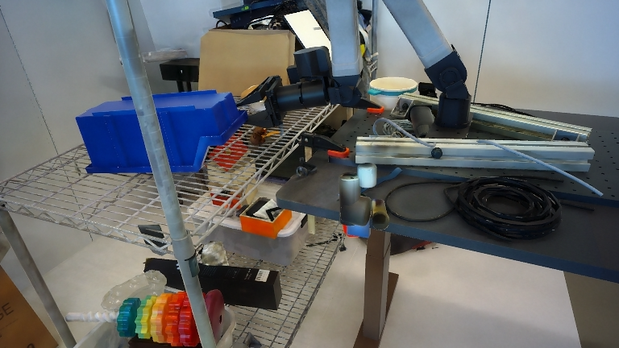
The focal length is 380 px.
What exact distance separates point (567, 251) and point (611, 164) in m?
0.287

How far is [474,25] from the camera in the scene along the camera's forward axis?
1.557 meters

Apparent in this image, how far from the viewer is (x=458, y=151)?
678 millimetres

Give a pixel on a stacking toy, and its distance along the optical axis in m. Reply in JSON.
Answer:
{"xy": [168, 310], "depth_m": 0.978}

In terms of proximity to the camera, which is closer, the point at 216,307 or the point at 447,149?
the point at 447,149

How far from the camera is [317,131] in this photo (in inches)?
75.35

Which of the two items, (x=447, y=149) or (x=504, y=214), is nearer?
(x=504, y=214)

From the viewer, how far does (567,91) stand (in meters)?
1.542

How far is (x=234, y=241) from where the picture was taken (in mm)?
1443

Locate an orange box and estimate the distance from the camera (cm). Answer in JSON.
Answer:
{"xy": [263, 213], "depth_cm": 130.9}

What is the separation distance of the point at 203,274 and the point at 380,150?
31.34 inches

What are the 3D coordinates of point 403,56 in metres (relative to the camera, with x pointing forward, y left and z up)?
(1.719, -0.422, 0.528)

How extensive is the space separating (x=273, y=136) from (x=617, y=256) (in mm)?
1832

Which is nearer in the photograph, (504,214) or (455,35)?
(504,214)

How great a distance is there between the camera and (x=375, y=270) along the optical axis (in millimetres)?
1031

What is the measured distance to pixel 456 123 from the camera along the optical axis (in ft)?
2.472

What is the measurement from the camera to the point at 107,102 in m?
0.873

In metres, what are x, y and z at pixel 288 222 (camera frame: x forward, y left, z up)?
(1.377, 0.077, -0.176)

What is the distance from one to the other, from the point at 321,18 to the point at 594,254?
1.169 metres
